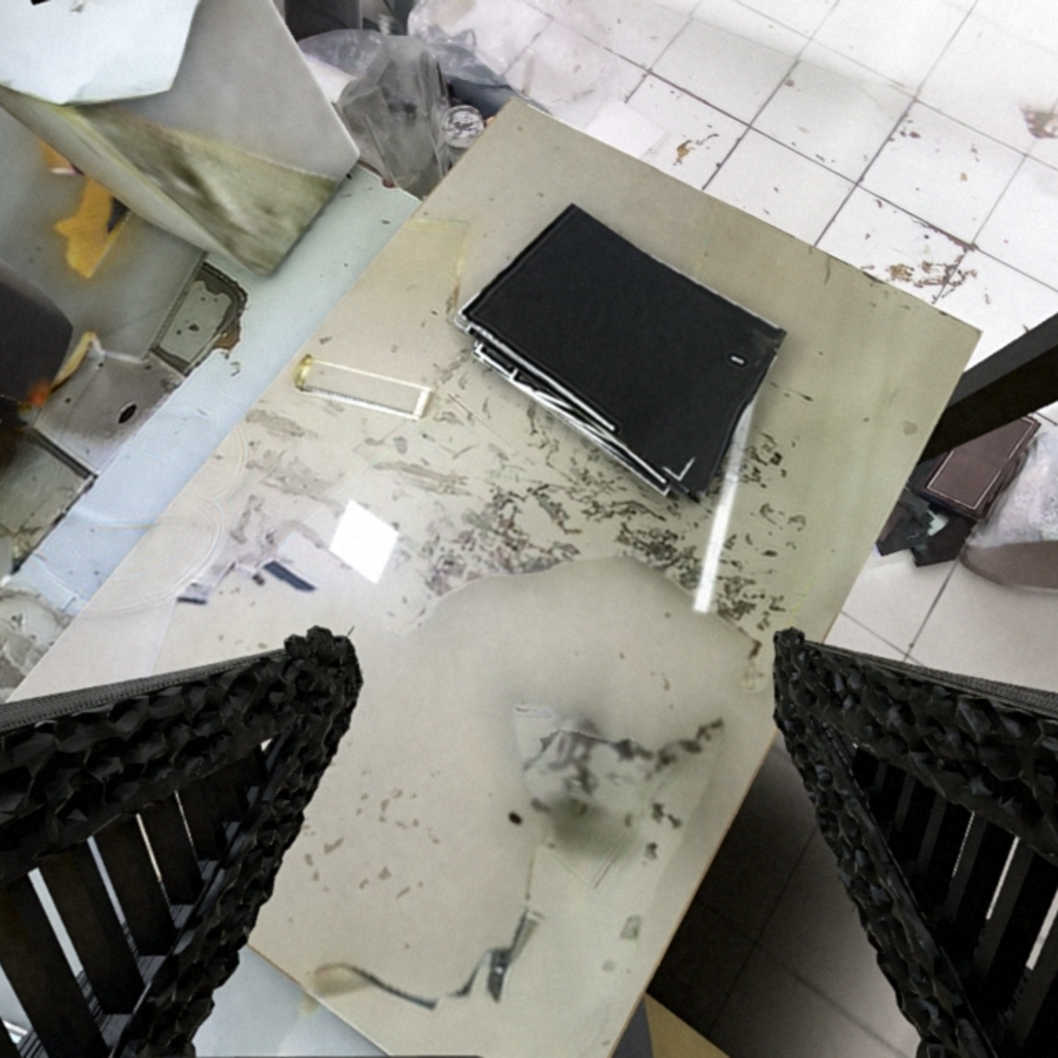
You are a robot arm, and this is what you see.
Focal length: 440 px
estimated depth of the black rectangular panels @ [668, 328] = 19.6 centimeters
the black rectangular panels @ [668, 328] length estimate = 11.9 centimeters
